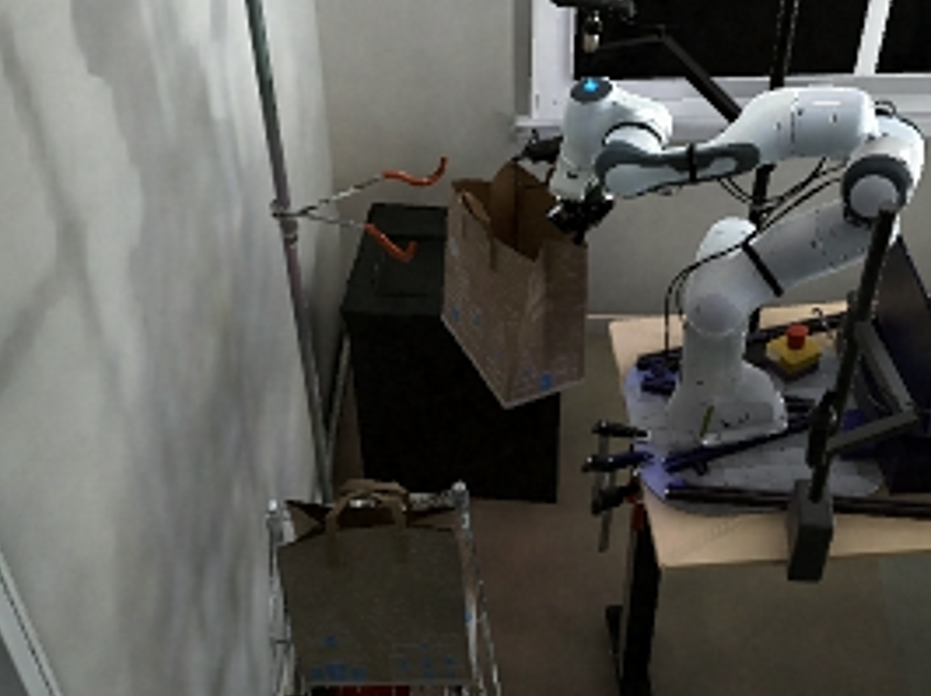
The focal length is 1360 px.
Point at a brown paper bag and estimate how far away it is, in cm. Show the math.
Location: (418, 631)
Endpoints: (284, 582), (472, 582)
Size in the image = 472 - 284 = 188 px
Real size: about 31.1 cm
Depth = focal length * real size / size in the image = 1360 * 31.1 / 188 = 225.0 cm
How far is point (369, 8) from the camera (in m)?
3.717
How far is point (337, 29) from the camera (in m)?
3.777
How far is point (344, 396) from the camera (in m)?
4.395
